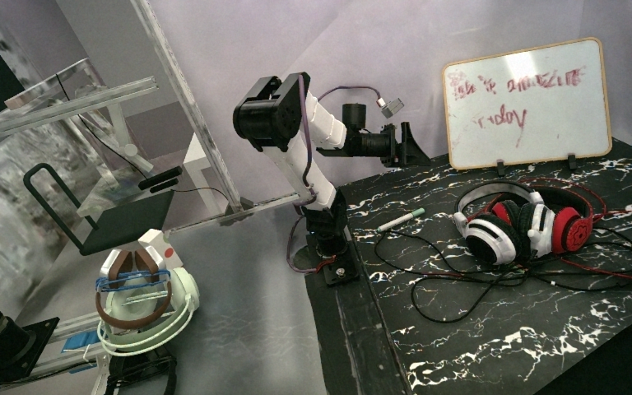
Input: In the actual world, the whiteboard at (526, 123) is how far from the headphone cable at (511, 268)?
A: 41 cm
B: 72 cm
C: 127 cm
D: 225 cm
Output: A
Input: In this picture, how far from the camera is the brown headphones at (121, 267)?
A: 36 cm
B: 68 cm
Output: B
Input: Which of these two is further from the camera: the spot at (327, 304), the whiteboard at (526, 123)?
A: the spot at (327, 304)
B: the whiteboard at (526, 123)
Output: B
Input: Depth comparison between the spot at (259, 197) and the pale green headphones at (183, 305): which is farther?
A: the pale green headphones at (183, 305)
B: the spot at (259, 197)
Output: B
